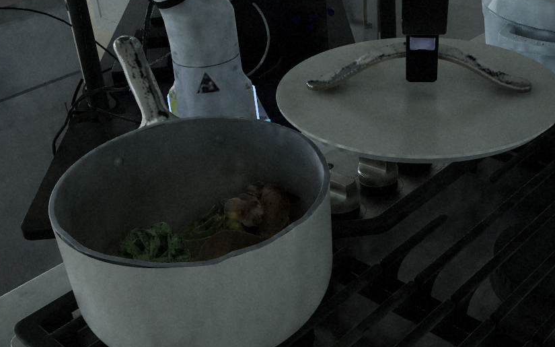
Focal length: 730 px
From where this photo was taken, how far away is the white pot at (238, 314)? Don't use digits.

Four hundred seventy-one millimetres.

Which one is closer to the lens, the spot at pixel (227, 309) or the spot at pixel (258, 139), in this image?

The spot at pixel (227, 309).

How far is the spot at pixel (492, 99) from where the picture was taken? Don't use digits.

Four hundred eighty-nine millimetres.

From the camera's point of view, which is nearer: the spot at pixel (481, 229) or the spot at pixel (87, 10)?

The spot at pixel (481, 229).

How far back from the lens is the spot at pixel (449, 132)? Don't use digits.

Four hundred fifty-one millimetres.

